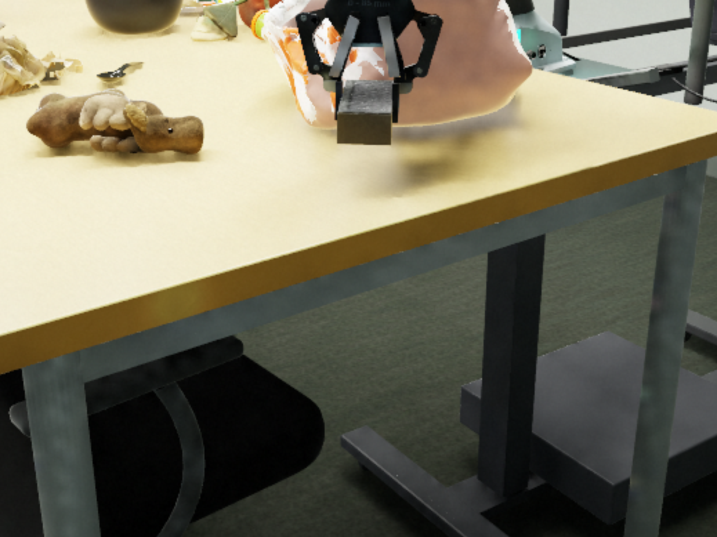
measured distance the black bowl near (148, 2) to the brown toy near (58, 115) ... 649 mm.
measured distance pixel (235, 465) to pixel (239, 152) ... 352 mm.
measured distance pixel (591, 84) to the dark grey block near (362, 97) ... 505 mm.
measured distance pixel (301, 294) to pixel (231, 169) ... 207 mm.
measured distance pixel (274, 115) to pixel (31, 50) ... 570 mm.
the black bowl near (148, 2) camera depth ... 1641 mm.
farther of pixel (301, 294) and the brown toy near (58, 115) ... The brown toy near (58, 115).
